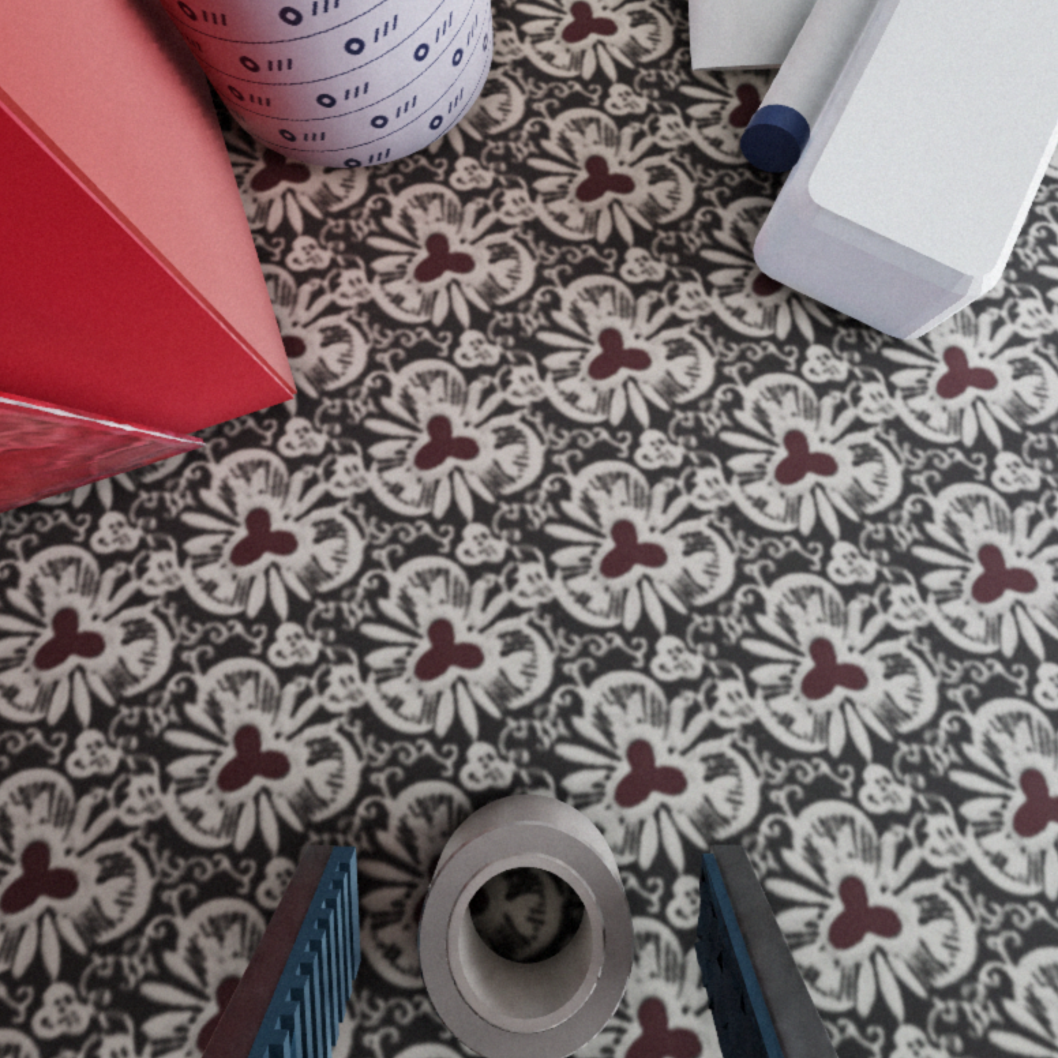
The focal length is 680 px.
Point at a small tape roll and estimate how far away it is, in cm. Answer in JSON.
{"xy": [475, 998], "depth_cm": 12.1}
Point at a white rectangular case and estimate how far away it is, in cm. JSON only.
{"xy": [915, 122], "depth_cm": 14.8}
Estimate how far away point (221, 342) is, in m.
0.13
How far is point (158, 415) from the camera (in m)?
0.15
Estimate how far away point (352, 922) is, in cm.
12.3
